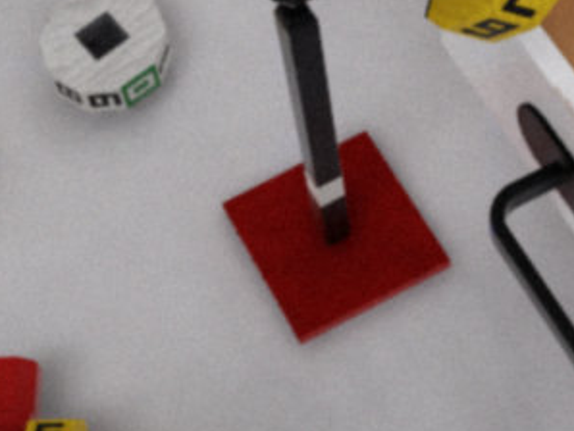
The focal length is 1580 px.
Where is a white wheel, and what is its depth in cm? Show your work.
Pixel: (110, 35)
Edge pixels: (46, 67), (165, 27)
Size in the image = sqrt((165 - 46)^2 + (67 - 27)^2) = 126 px
True size: about 6.0 cm
Distance = focal length * true size / size in the image = 1580 * 6.0 / 126 = 75.2 cm
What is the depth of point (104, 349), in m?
0.71
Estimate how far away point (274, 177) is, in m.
0.73
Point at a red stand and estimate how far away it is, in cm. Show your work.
Pixel: (357, 256)
Edge pixels: (225, 211), (367, 134)
Size in the image = sqrt((367 - 225)^2 + (211 - 134)^2) = 162 px
True size: about 7.6 cm
Distance = focal length * true size / size in the image = 1580 * 7.6 / 162 = 74.1 cm
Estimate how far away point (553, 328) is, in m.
0.53
